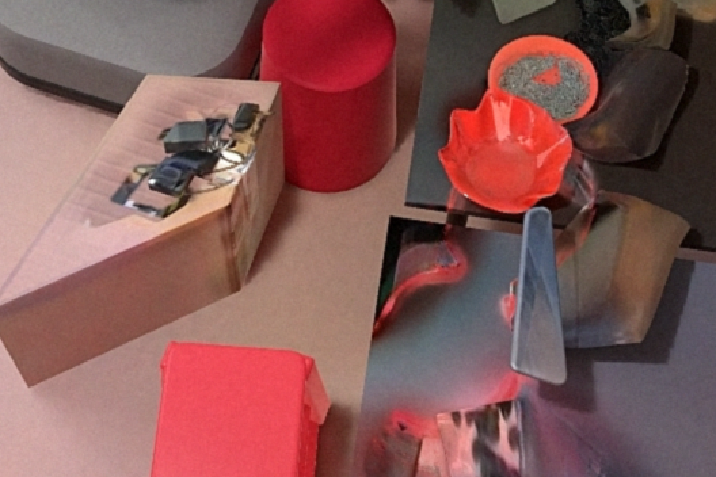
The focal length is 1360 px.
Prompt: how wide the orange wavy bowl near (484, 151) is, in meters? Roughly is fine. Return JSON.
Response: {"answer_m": 0.2}

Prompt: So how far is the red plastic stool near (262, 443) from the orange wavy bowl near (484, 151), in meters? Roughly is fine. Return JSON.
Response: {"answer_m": 0.6}

